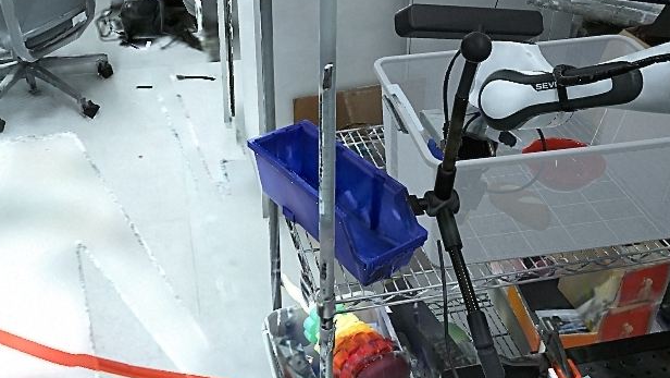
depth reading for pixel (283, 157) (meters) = 1.63
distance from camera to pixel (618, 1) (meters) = 2.18
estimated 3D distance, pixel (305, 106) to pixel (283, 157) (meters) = 0.87
